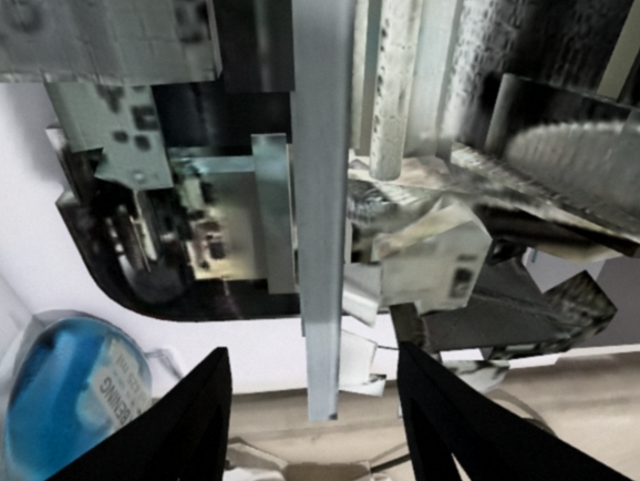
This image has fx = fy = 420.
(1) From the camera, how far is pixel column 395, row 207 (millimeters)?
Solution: 157
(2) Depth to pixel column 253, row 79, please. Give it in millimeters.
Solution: 114
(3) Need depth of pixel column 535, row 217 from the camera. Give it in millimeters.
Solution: 155
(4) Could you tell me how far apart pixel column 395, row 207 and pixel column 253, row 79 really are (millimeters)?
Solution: 70
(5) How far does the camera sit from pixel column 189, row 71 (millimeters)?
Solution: 113
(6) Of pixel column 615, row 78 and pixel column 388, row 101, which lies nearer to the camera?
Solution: pixel column 615, row 78
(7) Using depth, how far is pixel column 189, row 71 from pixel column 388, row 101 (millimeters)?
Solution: 70
